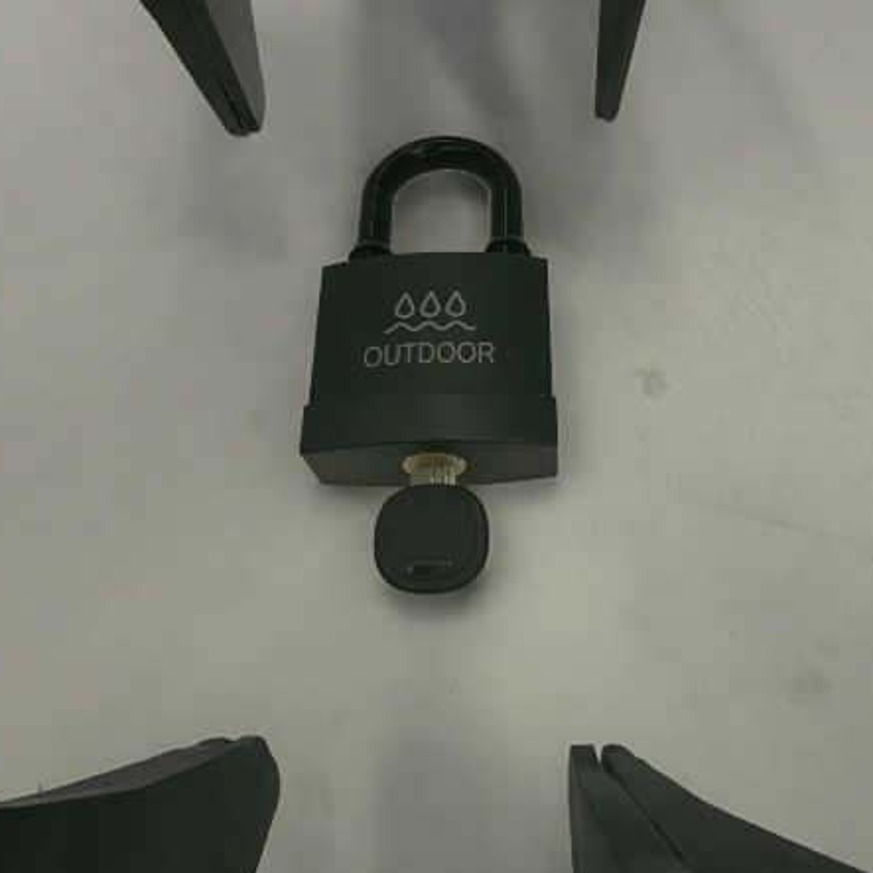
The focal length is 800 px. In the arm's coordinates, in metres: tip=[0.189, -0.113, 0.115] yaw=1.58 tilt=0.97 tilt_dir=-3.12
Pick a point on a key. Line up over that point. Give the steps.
Key: pixel (442, 533)
Where the gripper would land: (462, 752)
Gap right in the image ≈ -0.005 m
Gap up in the image ≈ 0.043 m
Image right, in the arm's axes = (cos(yaw), sin(yaw)) = (cos(1.58), sin(1.58)) = (-0.009, 1.000)
Image up, in the arm's axes = (-sin(yaw), cos(yaw)) = (-1.000, -0.009)
Move = gap right × image right + gap up × image up = -0.005 × (-0.009, 1.000) + 0.043 × (-1.000, -0.009) = (-0.043, -0.005) m
Goal = tip + move = (0.189, -0.113) + (-0.043, -0.005) = (0.146, -0.118) m
Length of the move = √((-0.043)² + (-0.005)²) = 0.043 m
Lined up already (within 0.02 m)? 0.043 ≥ 0.02, so no
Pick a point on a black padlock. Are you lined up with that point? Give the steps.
Black padlock: pixel (473, 383)
Where the gripper would land: (462, 752)
Gap right in the image ≈ 0.002 m
Gap up in the image ≈ 0.074 m
Image right, in the arm's axes = (cos(yaw), sin(yaw)) = (cos(1.58), sin(1.58)) = (-0.009, 1.000)
Image up, in the arm's axes = (-sin(yaw), cos(yaw)) = (-1.000, -0.009)
Move = gap right × image right + gap up × image up = 0.002 × (-0.009, 1.000) + 0.074 × (-1.000, -0.009) = (-0.074, 0.001) m
Goal = tip + move = (0.189, -0.113) + (-0.074, 0.001) = (0.115, -0.112) m
Length of the move = √((-0.074)² + 0.001²) = 0.074 m
Lined up (within 0.02 m)? 0.074 ≥ 0.02, so no
